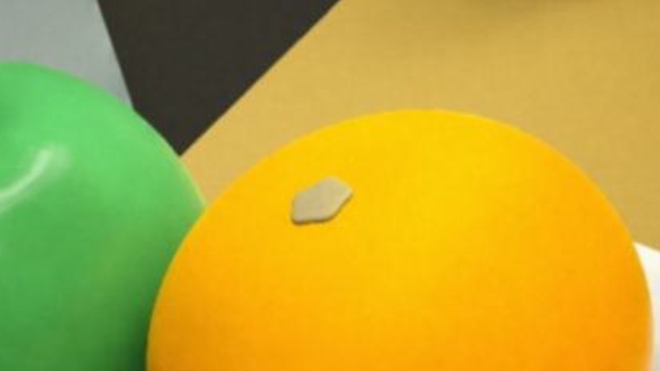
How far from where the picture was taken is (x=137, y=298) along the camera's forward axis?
529 millimetres

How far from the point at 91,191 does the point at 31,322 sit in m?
0.02

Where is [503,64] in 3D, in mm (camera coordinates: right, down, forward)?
(35, -24, 683)

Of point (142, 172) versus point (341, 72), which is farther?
point (341, 72)

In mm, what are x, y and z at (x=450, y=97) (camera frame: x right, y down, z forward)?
(24, -17, 676)

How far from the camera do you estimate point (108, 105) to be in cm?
54.7

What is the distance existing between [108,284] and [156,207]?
17 millimetres

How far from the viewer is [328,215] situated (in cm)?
50.0

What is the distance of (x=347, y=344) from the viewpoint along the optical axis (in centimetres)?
48.5

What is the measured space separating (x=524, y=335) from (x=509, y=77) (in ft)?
0.64

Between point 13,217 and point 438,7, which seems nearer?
point 13,217

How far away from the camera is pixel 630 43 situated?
675 millimetres

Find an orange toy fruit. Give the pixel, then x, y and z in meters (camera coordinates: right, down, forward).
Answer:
(384, 365), at (0.008, 0.025, 0.483)

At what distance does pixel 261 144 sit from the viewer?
682 mm

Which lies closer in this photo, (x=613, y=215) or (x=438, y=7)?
(x=613, y=215)

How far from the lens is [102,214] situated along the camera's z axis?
20.79 inches

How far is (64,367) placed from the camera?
52.3 centimetres

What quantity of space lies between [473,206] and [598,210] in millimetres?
23
